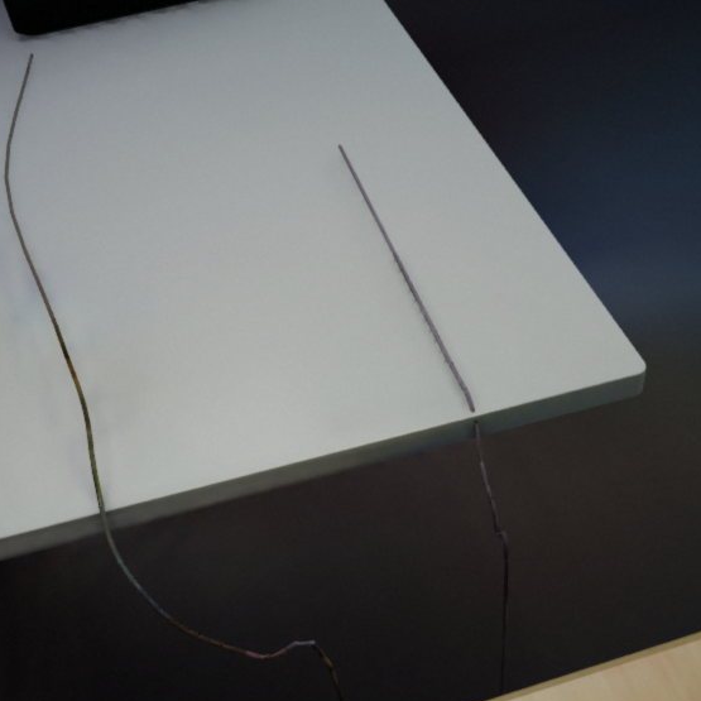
Prompt: How far back from the lens is point x=700, y=345?
Response: roughly 1.86 m

Prompt: Are the camera and point x=393, y=99 less than 0.5 m apart?
Response: no

Prompt: For point x=495, y=480 and point x=449, y=129, how much farther from the camera is the first?
Response: roughly 0.57 m

Prompt: What's the straight distance from point x=449, y=129 over to point x=161, y=611?
Response: roughly 0.63 m

Prompt: If you measured from the camera, would point x=161, y=611 or point x=657, y=416 be closer?
Response: point x=161, y=611

Prompt: Tell me the distance between the camera and point x=442, y=489.
Response: roughly 1.67 m

